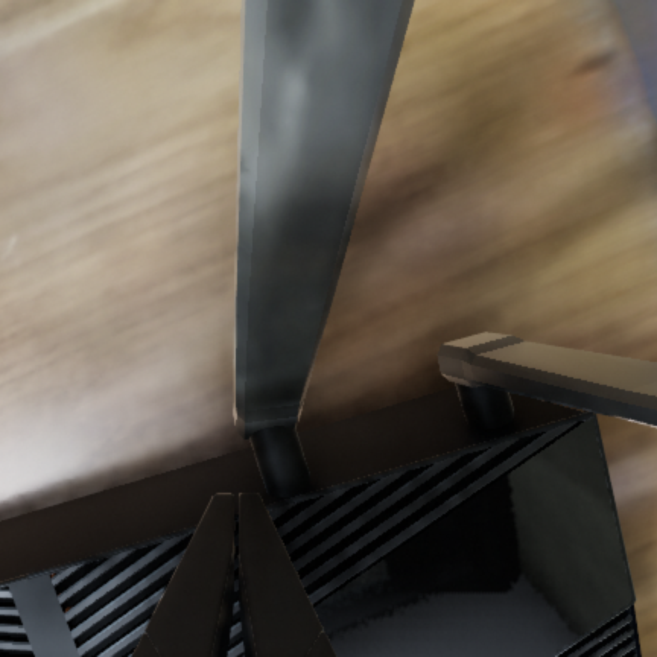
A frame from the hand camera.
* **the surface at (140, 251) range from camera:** 18 centimeters
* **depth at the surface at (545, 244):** 17 centimeters
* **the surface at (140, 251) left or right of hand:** left
